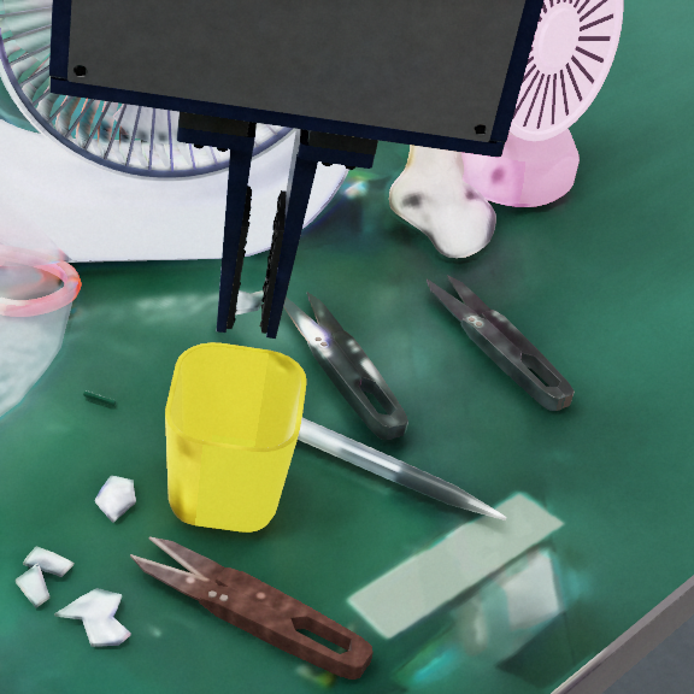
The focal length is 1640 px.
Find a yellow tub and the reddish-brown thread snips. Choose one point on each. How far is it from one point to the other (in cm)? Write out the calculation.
Yellow tub: at (256, 409), depth ~ 70.2 cm
Reddish-brown thread snips: at (247, 600), depth ~ 64.4 cm
Gap in the image plane ~ 7.3 cm
Depth gap = 70.2 - 64.4 = 5.8 cm
Straight-line distance = sqrt(gap in the image plane**2 + depth gap**2) = sqrt(7.3**2 + 5.8**2) = 9.3 cm
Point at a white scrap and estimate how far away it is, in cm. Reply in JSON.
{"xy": [116, 504], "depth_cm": 67.7}
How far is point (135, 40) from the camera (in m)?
0.530
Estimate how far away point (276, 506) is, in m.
0.679
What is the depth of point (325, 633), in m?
0.644
